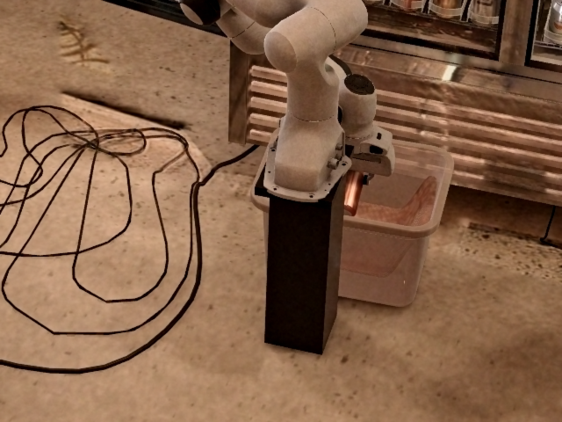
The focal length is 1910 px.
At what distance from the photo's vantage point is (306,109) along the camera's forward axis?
402.8 cm

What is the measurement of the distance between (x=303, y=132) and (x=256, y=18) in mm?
263

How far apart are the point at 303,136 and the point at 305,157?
46 millimetres

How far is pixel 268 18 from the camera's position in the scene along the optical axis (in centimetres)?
399.6

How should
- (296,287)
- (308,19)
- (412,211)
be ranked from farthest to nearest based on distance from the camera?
1. (412,211)
2. (296,287)
3. (308,19)

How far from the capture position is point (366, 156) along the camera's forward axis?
14.587 feet

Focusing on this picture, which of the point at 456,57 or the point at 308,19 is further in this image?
the point at 456,57

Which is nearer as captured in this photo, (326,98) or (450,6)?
(326,98)

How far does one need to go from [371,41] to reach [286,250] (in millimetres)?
622

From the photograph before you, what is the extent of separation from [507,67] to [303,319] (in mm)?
776

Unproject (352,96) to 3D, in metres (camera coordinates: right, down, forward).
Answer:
(0.162, -0.259, 4.308)

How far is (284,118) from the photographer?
4129 millimetres

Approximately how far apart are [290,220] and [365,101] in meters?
0.334

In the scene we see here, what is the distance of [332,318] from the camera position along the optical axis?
14.746ft

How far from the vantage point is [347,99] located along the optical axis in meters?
4.319

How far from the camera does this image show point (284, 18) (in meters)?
3.926

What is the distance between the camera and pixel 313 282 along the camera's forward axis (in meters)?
4.313

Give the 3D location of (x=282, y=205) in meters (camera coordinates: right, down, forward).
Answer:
(0.003, -0.013, 4.195)

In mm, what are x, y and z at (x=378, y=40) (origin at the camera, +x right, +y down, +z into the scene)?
(233, -410, 4582)

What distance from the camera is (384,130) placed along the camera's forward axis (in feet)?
14.560

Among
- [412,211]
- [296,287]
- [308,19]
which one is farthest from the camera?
[412,211]

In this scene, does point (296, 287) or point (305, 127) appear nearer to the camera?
point (305, 127)

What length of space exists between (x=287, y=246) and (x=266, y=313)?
0.724 ft
